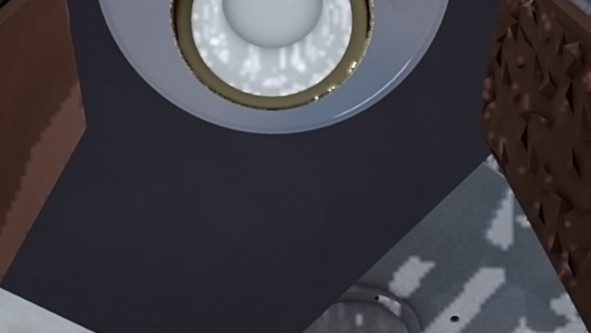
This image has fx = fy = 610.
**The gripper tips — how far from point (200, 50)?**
0.5 inches

